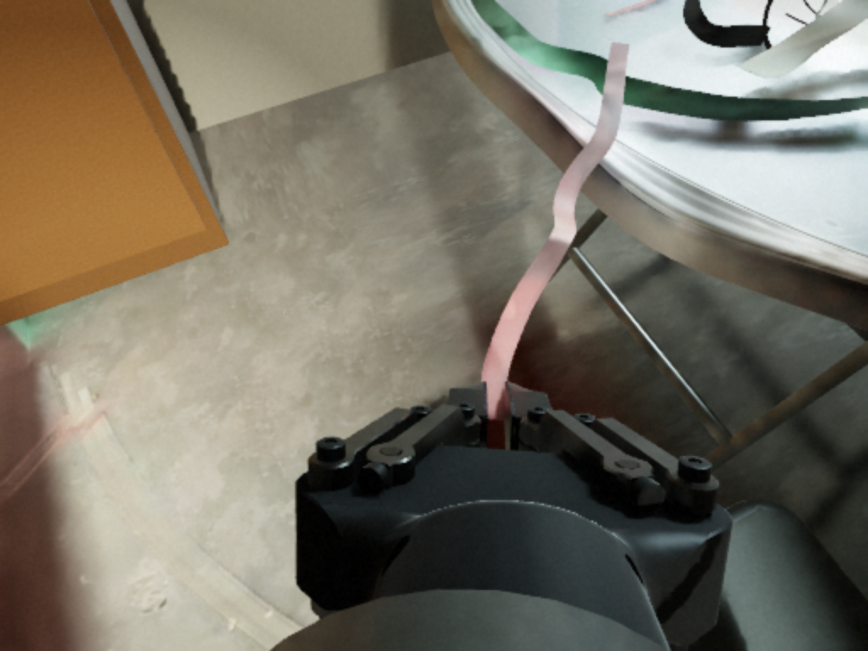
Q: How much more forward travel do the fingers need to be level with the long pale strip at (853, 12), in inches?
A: Approx. 10.2 in
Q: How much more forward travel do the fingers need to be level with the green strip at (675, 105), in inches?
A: Approx. 8.6 in
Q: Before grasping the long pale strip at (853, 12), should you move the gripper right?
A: Yes
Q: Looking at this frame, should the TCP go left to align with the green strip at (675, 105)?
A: No
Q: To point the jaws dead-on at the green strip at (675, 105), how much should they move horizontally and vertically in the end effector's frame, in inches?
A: 5.0 in to the right / 5.6 in up
